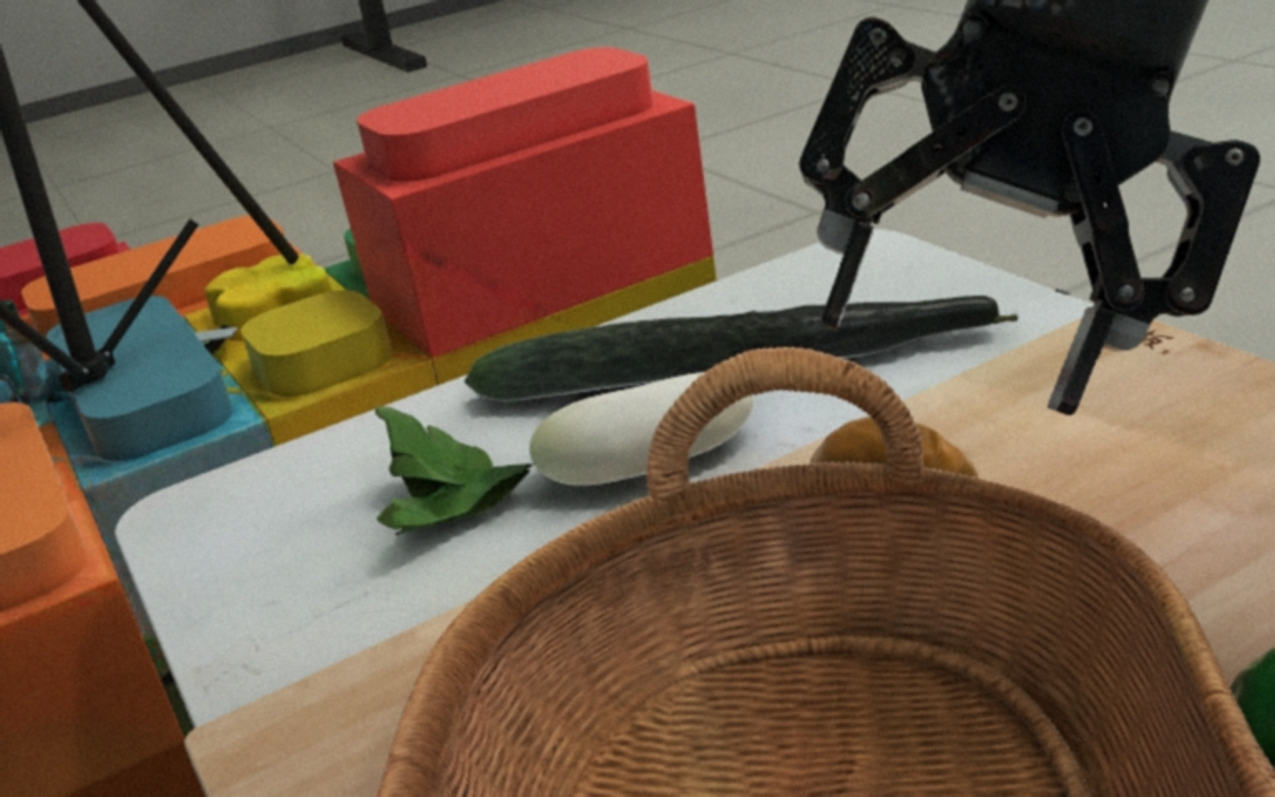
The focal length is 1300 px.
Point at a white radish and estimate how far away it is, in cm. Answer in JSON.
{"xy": [616, 427], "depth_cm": 70.6}
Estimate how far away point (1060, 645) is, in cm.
50.1
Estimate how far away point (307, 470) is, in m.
0.794
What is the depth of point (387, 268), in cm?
117.8
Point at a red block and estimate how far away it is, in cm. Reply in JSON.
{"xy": [460, 166], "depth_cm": 113.1}
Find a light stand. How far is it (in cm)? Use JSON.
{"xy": [83, 352], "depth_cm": 111.1}
